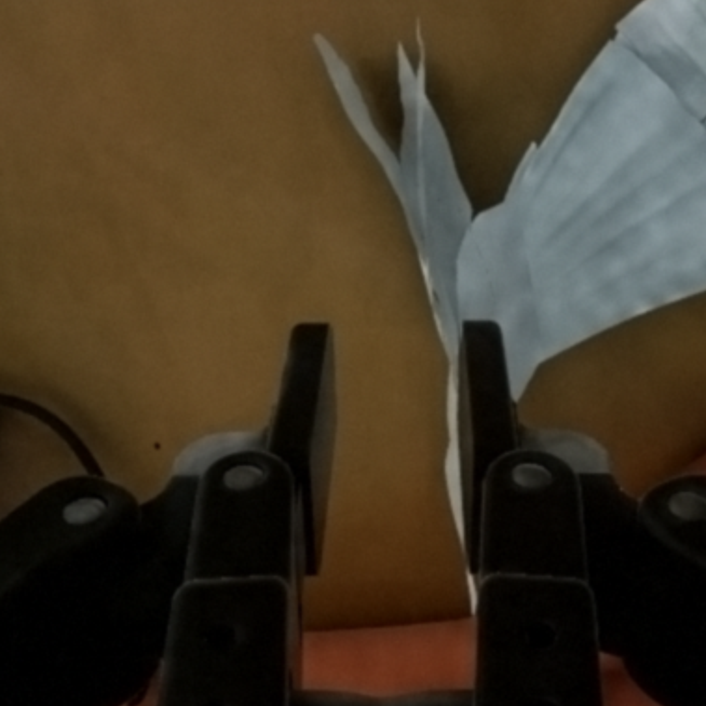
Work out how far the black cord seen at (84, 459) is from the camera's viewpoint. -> 11.5 inches
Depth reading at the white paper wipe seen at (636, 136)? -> 8.7 inches
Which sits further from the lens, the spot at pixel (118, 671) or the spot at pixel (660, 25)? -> The spot at pixel (660, 25)
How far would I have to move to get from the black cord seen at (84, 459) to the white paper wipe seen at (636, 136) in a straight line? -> 6.8 inches
